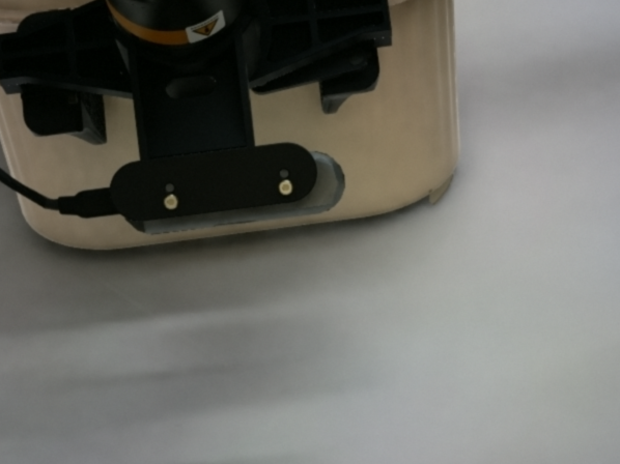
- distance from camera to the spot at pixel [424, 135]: 38.4 inches
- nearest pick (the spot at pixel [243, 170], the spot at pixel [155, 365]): the spot at pixel [243, 170]
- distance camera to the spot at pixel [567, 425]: 33.2 inches
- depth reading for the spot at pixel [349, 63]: 33.6 inches
